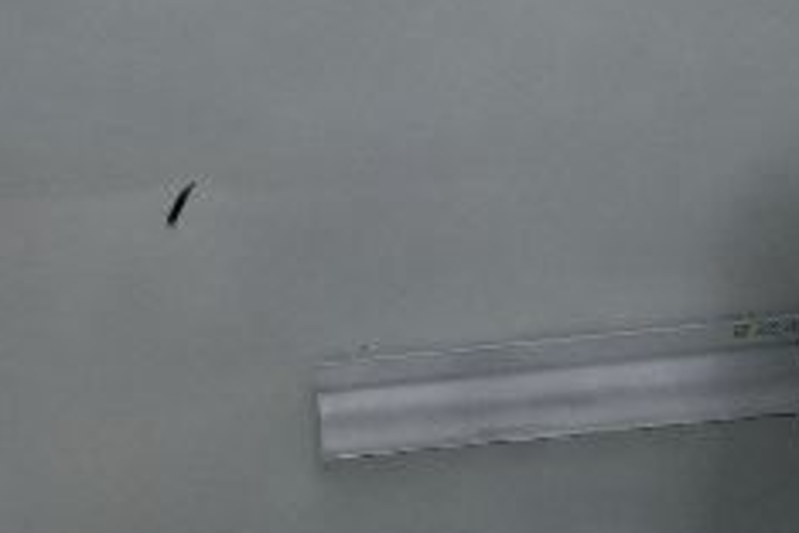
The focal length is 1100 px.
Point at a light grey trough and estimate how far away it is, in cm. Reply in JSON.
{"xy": [425, 415], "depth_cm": 68.2}
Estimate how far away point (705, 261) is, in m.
0.643
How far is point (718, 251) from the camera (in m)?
0.639
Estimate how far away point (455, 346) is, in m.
0.677
